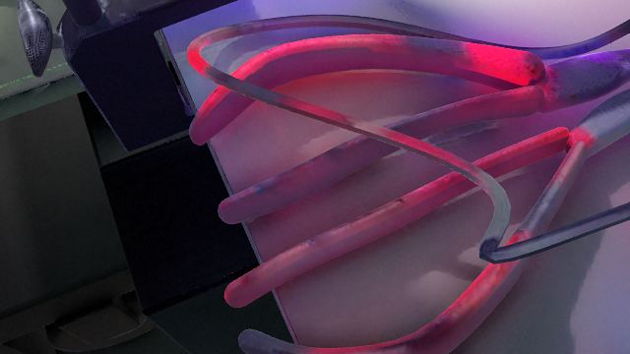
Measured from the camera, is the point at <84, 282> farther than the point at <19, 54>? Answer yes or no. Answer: yes
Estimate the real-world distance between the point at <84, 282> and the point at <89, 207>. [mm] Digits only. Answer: 88
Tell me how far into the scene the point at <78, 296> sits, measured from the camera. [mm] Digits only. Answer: 713
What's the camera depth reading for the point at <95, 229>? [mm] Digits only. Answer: 721
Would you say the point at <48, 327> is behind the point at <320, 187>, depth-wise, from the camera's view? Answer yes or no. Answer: yes
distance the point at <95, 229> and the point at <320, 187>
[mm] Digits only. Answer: 599
